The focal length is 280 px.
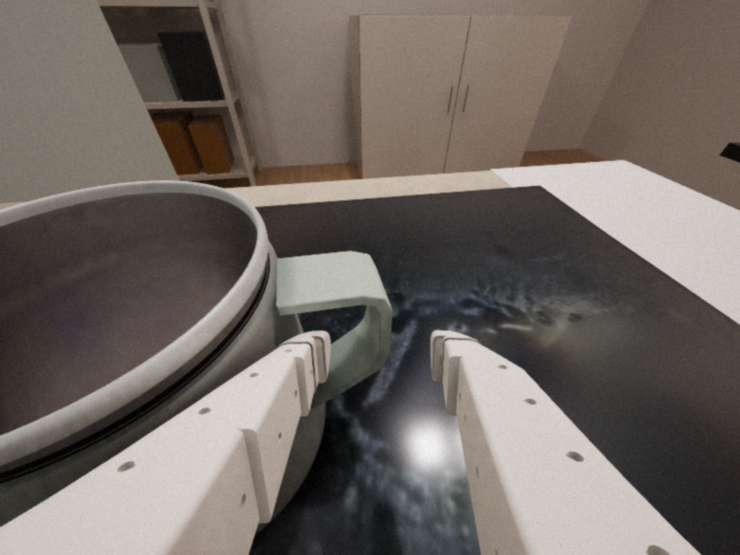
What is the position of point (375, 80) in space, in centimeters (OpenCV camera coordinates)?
(3.0, -112.8, 162.6)

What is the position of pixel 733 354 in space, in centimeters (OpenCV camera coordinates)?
(20.3, 4.3, 15.9)

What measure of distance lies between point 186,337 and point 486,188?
0.331 meters

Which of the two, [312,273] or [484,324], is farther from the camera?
[484,324]

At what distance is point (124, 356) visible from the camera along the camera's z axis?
119mm

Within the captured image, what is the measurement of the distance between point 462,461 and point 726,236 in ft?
1.040

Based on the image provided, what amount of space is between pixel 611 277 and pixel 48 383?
0.996ft

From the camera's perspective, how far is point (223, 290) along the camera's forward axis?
126mm

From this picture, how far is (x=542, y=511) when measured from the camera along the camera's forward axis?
0.086ft

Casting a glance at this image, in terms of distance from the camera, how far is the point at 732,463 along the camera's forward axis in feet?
0.391

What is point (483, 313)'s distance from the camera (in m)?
0.180

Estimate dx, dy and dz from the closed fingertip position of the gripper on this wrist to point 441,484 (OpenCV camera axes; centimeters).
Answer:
(2.6, 6.6, 3.7)

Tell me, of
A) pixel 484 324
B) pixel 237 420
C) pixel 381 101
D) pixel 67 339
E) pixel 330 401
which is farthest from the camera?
pixel 381 101

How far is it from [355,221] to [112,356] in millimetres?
193

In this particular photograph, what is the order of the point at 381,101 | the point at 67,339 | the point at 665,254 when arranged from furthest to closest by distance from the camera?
the point at 381,101 → the point at 665,254 → the point at 67,339

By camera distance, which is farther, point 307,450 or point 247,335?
point 307,450

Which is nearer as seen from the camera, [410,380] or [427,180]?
[410,380]

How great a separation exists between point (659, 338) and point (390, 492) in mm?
177

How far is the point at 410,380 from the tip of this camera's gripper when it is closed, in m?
0.081

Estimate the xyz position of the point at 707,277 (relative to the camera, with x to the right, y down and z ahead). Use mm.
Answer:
(245, 0, 206)

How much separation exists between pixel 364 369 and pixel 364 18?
6.249 ft

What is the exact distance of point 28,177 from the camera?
37.7cm

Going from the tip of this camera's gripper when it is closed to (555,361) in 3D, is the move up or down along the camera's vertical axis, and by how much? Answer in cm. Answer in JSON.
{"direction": "down", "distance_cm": 2.9}

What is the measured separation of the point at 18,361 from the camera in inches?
3.39

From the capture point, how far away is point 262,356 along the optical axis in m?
0.068

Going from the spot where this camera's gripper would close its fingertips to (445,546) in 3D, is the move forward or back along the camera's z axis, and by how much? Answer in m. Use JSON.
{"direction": "forward", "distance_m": 0.024}

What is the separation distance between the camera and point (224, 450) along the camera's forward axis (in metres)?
0.034
